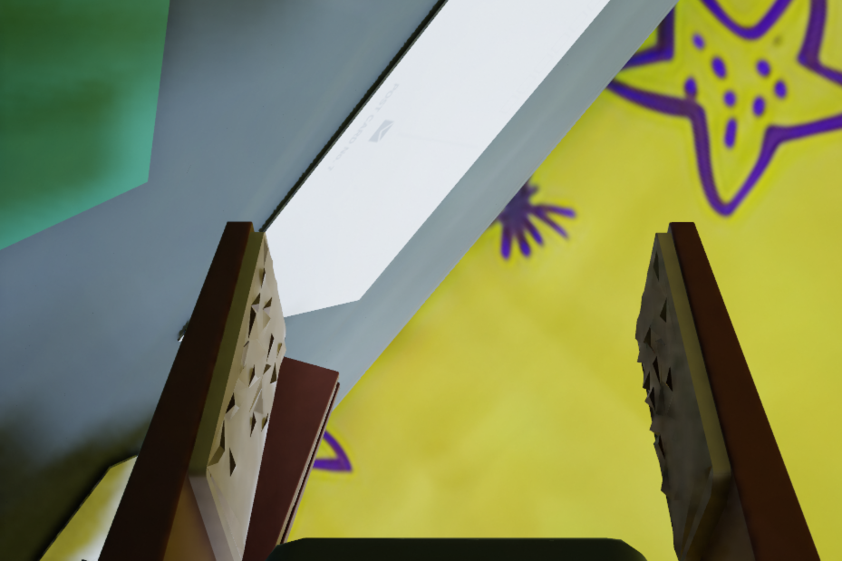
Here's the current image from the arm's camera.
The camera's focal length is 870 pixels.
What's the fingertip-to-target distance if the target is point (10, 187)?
about 68 mm
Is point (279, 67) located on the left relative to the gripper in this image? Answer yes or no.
yes
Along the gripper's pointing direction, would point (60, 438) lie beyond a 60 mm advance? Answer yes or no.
no
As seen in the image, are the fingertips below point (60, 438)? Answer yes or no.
no
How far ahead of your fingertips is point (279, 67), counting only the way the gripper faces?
about 51 mm
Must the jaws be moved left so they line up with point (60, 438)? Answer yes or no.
yes
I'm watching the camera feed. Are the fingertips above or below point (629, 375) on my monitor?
above
